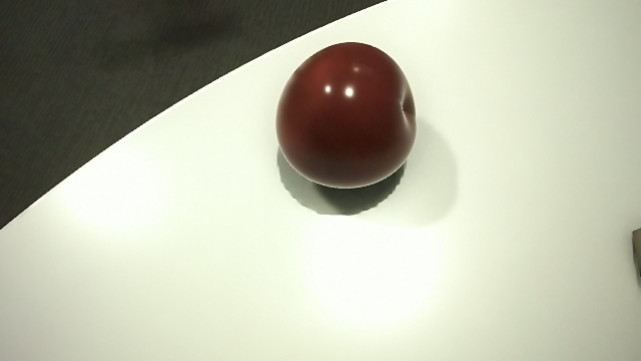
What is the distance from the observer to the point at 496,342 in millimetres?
158

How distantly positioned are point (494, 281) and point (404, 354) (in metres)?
0.044

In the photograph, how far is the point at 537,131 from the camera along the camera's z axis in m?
0.188

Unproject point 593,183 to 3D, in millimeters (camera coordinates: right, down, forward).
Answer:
(112, 1, 178)

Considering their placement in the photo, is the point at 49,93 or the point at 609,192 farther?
the point at 49,93

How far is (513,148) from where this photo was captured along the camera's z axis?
185mm

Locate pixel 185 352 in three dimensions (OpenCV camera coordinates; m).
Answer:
(-0.050, 0.064, 0.161)

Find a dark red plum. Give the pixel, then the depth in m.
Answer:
(340, 94), 0.140 m

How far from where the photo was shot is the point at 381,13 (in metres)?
0.214

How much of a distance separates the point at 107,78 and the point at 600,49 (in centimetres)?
115.6

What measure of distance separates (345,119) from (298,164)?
0.087 feet

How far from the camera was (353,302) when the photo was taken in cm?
16.5

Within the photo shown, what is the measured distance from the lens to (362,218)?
17.7 centimetres

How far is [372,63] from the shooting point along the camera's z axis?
14.4 centimetres

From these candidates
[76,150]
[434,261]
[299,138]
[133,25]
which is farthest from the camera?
[133,25]

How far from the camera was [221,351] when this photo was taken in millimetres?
161

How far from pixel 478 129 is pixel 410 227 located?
54 mm

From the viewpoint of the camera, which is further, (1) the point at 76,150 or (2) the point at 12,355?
(1) the point at 76,150
